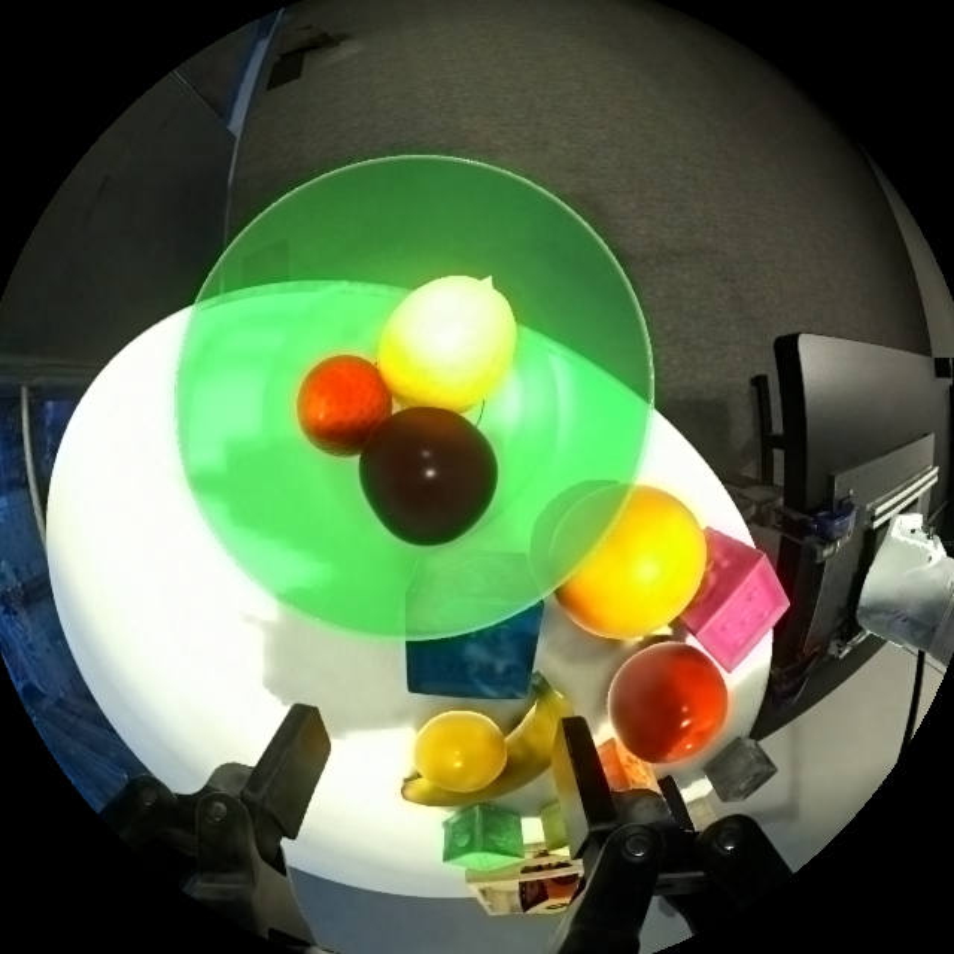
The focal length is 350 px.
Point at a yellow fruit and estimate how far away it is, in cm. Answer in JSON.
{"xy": [453, 744], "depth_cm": 15.5}
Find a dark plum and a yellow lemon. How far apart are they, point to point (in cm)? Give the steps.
Dark plum: pixel (449, 468), depth: about 11.2 cm
Yellow lemon: pixel (471, 340), depth: about 11.2 cm
Difference in the image plane: about 4.4 cm
Depth difference = 11.2 - 11.2 = 0.0 cm
Straight-line distance = sqrt(difference in the image plane^2 + depth difference^2) = sqrt(4.4^2 + 0.0^2) = 4.4 cm
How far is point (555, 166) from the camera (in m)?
1.040
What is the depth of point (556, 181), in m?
1.055
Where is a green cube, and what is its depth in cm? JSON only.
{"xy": [476, 829], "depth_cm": 19.6}
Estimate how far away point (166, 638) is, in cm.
19.4
